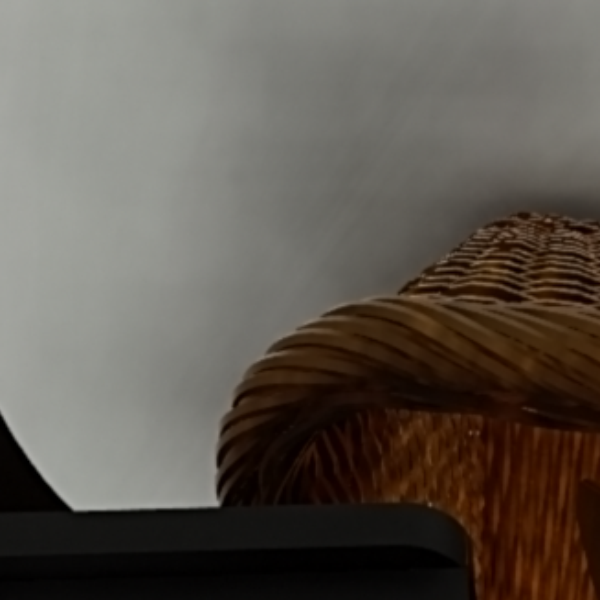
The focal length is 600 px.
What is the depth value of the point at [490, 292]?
9.6 centimeters

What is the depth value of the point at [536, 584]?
21.0 centimeters

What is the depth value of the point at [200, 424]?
26.6 centimeters

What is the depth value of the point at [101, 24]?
18.7 centimeters

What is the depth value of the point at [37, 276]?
26.2 centimeters

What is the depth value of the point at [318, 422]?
8.6 centimeters

